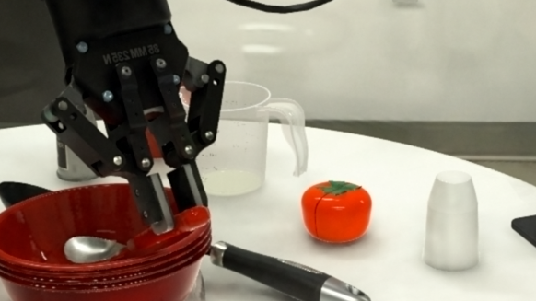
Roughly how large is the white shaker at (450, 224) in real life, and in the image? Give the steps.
Physical span ≈ 7.8 cm
Edge pixels: (450, 170), (450, 271)
Span in pixels = 271 - 170 = 101 px
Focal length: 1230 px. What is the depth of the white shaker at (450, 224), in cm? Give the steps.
Distance from the camera = focal length · physical span / span in pixels = 1230 · 7.8 / 101 = 95.0 cm
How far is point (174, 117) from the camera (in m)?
0.78
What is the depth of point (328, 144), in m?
1.22
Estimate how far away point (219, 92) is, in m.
0.80
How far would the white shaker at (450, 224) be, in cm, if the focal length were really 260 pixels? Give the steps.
Distance from the camera = focal length · physical span / span in pixels = 260 · 7.8 / 101 = 20.1 cm
